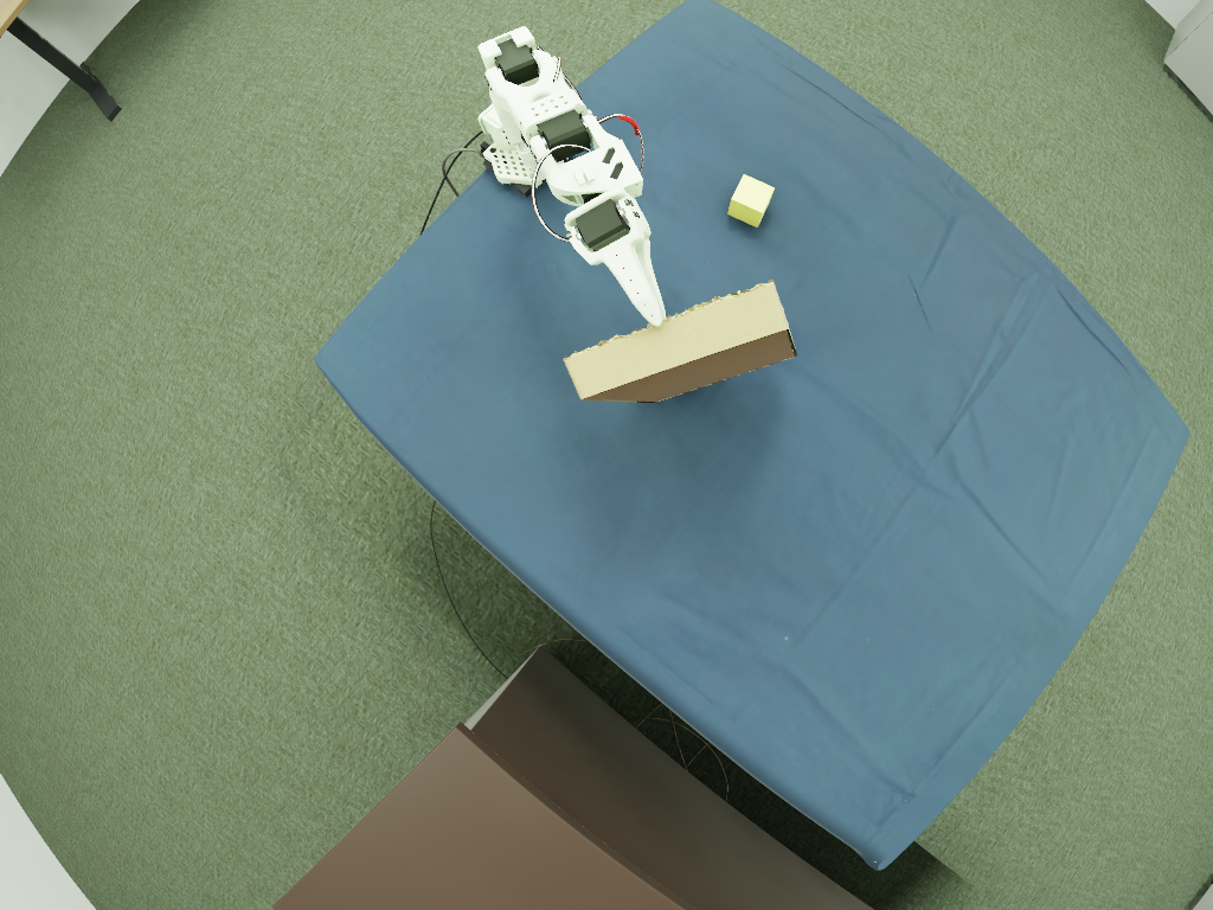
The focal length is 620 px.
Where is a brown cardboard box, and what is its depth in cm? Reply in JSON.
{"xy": [668, 351], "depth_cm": 43.9}
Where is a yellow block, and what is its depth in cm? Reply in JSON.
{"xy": [757, 200], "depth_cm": 66.6}
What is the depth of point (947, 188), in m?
0.69
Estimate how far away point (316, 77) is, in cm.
160.2
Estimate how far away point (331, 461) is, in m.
1.48
